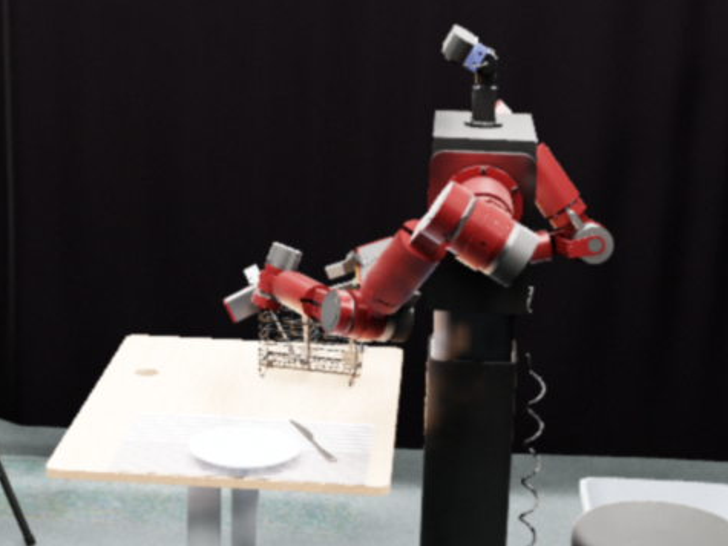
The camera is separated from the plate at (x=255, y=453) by 10 feet.
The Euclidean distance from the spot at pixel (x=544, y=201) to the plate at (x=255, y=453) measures 3 feet.
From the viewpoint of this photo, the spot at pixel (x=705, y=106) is 14 feet away.
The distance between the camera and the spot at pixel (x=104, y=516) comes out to 15 feet.
